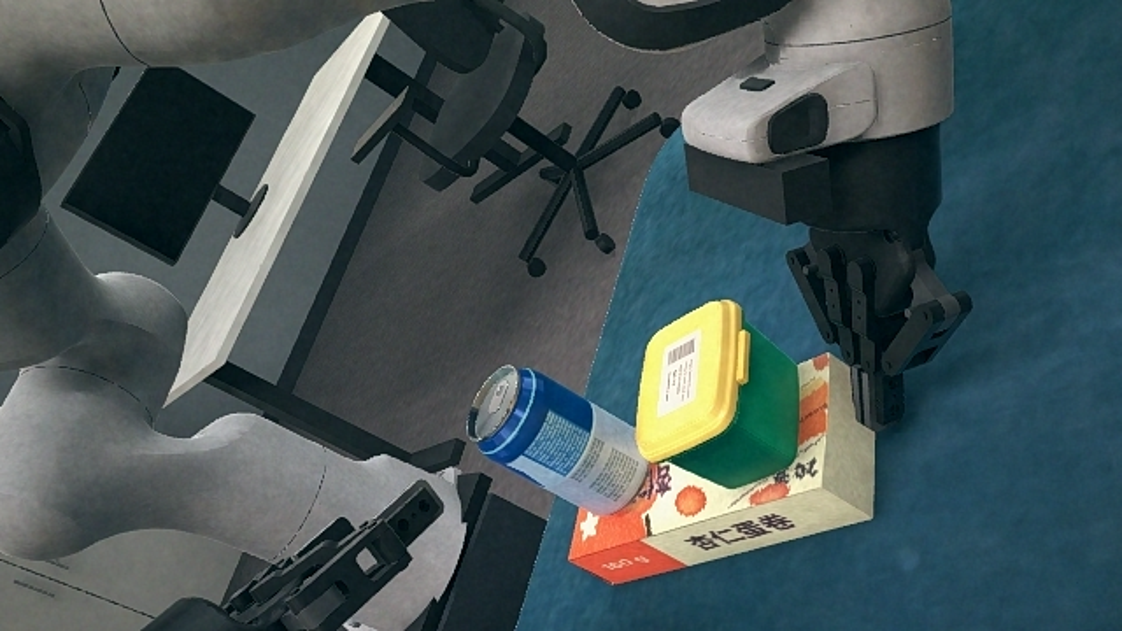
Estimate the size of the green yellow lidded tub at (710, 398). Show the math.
Real size: about 10.6 cm
Opposite edges: (717, 301), (717, 485)
Size in the image = 485 - 301 = 184 px
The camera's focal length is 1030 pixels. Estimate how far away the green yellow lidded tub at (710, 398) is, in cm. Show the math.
Depth = focal length * real size / size in the image = 1030 * 10.6 / 184 = 59.3 cm
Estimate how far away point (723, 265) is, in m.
0.82
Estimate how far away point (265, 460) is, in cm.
85.9
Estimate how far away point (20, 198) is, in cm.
54.2
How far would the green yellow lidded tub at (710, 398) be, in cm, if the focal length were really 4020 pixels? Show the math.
Depth = focal length * real size / size in the image = 4020 * 10.6 / 184 = 231.6 cm
